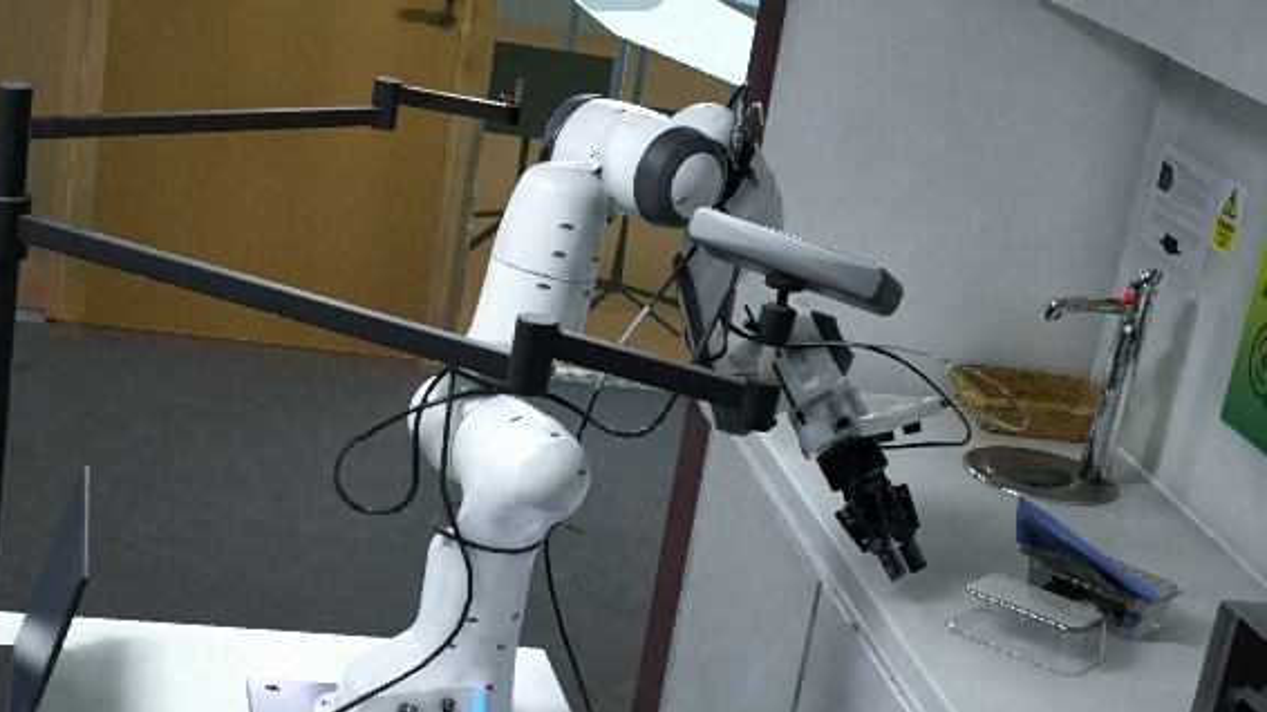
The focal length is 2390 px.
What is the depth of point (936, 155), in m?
3.488
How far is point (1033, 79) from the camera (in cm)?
346.7
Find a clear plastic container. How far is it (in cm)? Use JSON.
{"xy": [1001, 625], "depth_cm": 271.9}
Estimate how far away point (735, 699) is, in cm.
335.3
